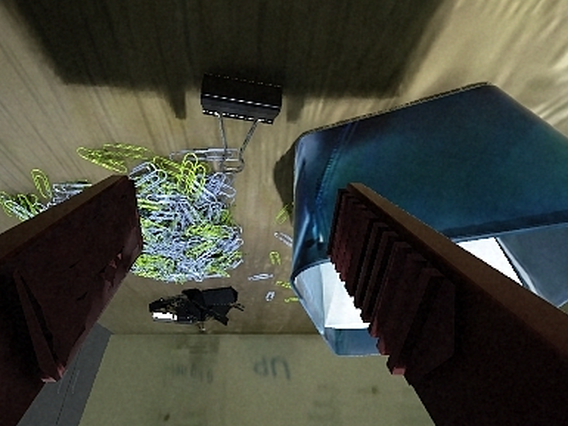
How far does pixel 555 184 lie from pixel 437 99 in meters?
0.073

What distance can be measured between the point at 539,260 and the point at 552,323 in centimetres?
17.8

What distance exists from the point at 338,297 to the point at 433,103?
134 millimetres

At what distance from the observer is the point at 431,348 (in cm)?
4.2

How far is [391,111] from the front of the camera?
0.168 m

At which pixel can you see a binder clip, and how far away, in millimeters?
(251, 93), 145 millimeters

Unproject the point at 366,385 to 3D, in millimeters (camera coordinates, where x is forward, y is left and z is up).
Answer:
(512, -141, -324)

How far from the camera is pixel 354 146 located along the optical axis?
0.154 metres

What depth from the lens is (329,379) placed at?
50.9cm

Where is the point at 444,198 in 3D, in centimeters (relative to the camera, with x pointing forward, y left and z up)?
(11.9, -6.0, 0.4)

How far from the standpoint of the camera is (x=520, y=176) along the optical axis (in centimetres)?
11.8

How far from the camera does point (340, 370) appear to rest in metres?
0.524

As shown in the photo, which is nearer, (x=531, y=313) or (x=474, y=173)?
(x=531, y=313)

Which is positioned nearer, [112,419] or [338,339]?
[338,339]

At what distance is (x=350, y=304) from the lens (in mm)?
205

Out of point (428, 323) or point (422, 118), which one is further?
point (422, 118)

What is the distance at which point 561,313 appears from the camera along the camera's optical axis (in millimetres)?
34
